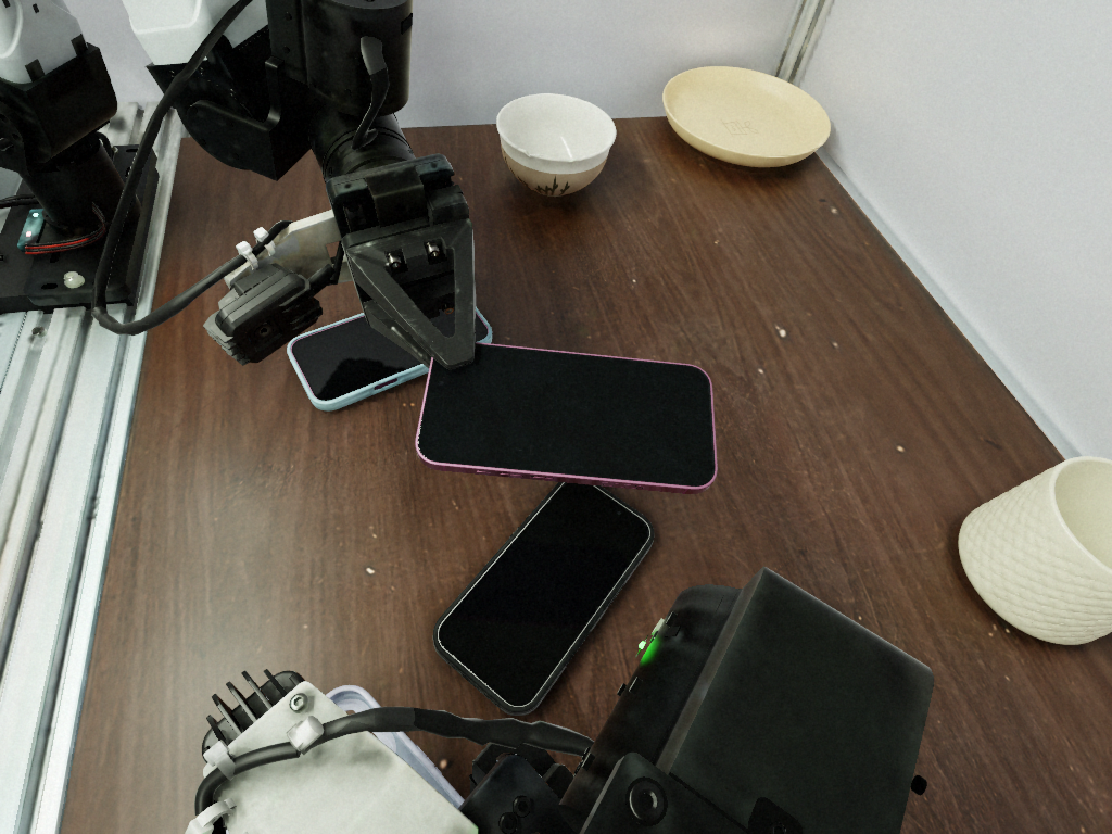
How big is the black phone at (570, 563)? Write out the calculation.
True span ≈ 14.5 cm
Opposite edges: (475, 675), (622, 503)
Span in the image = √((622 - 475)² + (675 - 503)²) = 226 px
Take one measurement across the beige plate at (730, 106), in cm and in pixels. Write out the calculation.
True span ≈ 19.8 cm
Opposite edges: (662, 96), (827, 138)
Span in the image = √((827 - 662)² + (138 - 96)²) = 170 px
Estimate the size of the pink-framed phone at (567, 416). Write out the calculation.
True span ≈ 14.7 cm
Opposite edges: (422, 403), (715, 431)
Span in the image = √((715 - 422)² + (431 - 403)²) = 294 px
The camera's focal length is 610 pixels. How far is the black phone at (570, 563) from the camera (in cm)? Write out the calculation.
Distance = focal length × true span / span in the image = 610 × 14.5 / 226 = 39.1 cm
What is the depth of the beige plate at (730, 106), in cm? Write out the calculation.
Distance = focal length × true span / span in the image = 610 × 19.8 / 170 = 71.0 cm
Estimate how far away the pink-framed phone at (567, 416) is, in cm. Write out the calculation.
Distance = focal length × true span / span in the image = 610 × 14.7 / 294 = 30.5 cm
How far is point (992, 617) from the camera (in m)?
0.411
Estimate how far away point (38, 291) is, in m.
0.470
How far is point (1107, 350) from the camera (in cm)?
49.3
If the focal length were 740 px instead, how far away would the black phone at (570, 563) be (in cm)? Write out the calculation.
Distance = focal length × true span / span in the image = 740 × 14.5 / 226 = 47.5 cm
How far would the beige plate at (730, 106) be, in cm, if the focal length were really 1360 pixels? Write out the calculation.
Distance = focal length × true span / span in the image = 1360 × 19.8 / 170 = 158.4 cm
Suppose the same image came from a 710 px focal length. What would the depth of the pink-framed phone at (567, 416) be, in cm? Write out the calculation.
Distance = focal length × true span / span in the image = 710 × 14.7 / 294 = 35.5 cm
